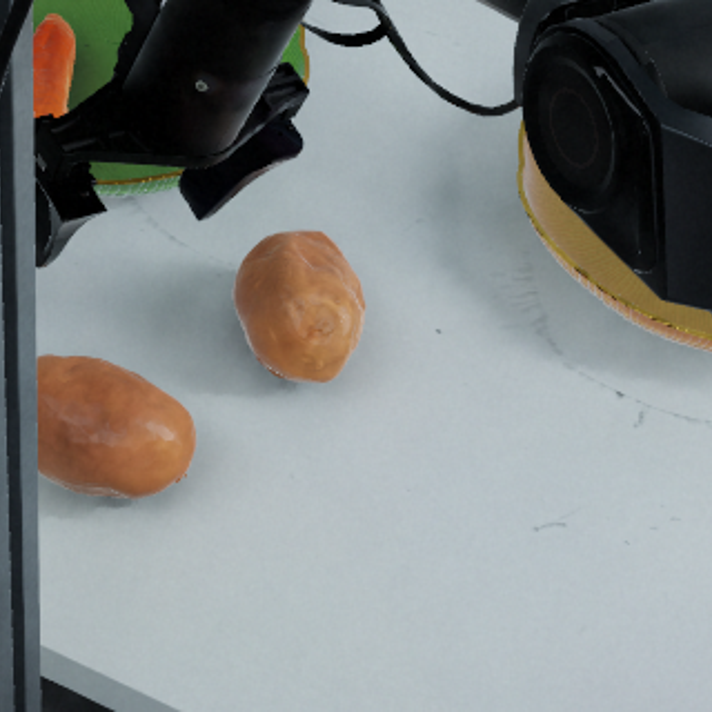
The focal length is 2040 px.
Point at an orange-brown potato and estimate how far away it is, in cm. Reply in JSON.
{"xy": [99, 439], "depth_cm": 95.1}
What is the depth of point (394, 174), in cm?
116.7
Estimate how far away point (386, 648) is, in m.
0.94
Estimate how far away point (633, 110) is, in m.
0.58
